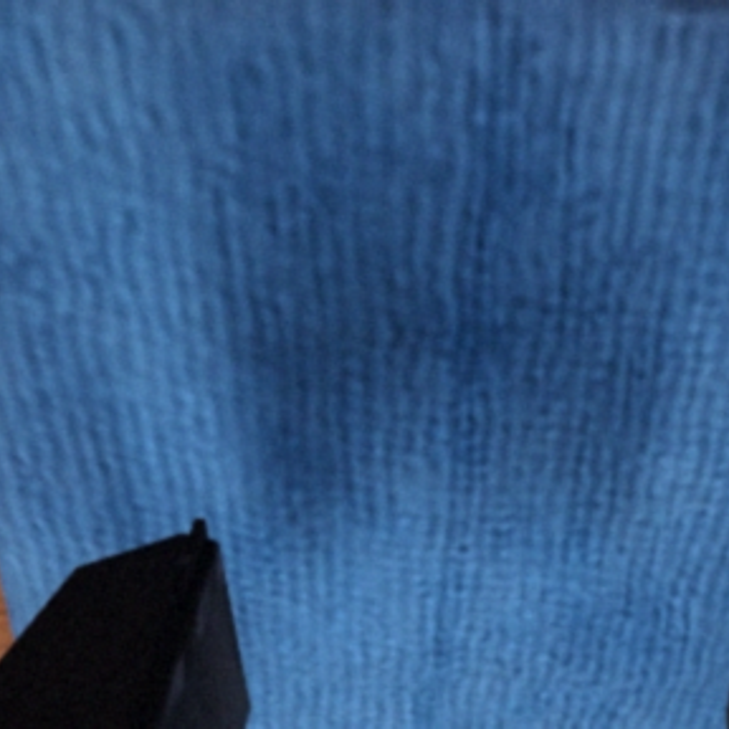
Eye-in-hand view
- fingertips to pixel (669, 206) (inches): 1.6
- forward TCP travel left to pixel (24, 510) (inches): 0.6
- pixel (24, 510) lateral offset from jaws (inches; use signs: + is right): -1.9
